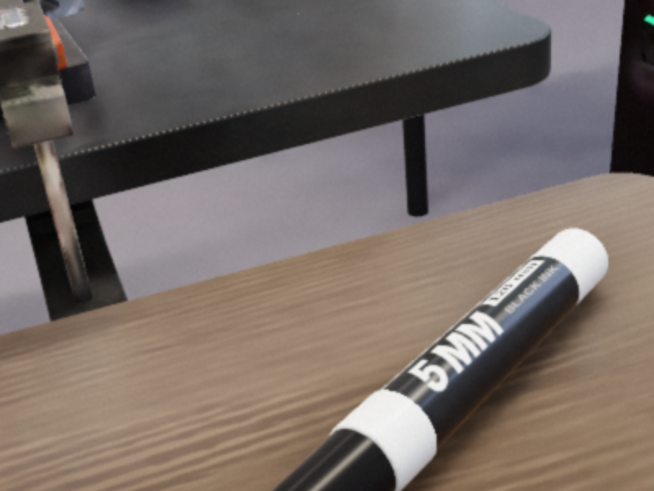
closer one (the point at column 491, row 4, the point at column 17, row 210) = The point at column 17, row 210.
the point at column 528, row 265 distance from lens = 24.6 cm.
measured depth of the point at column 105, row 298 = 29.1 cm.
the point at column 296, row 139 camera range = 31.6 cm.
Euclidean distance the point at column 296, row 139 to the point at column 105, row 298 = 7.8 cm.
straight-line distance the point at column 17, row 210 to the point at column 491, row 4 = 19.2 cm.
